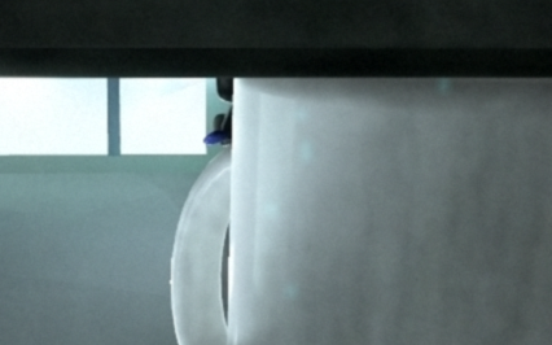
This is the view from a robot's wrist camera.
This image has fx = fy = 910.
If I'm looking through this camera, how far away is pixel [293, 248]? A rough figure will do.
0.12 m.
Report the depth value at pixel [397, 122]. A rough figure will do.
0.11 m.
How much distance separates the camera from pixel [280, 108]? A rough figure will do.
0.12 m.
